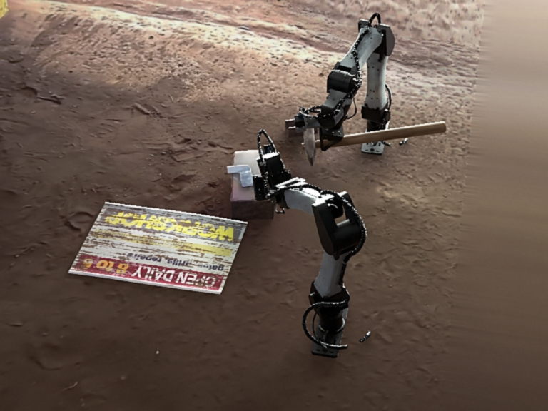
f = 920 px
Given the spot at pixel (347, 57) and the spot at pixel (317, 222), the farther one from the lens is the spot at pixel (347, 57).
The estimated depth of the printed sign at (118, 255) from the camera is 8.7 feet.
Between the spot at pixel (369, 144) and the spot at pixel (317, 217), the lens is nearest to the spot at pixel (317, 217).
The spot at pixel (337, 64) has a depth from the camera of 8.6 feet.
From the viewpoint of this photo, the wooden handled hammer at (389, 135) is 9.1 feet away.
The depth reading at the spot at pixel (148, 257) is 8.7 feet.
